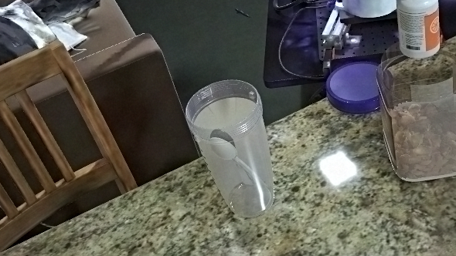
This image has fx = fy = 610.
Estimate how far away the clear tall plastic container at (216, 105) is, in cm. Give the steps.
True size ≈ 19.7 cm
Edges: (219, 81), (241, 216)
Size in the image = √((241 - 219)² + (216 - 81)²) = 137 px
Distance = focal length · true size / size in the image = 610 · 19.7 / 137 = 87.7 cm
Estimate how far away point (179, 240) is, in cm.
86.9
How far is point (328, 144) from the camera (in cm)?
96.1
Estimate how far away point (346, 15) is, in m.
1.528
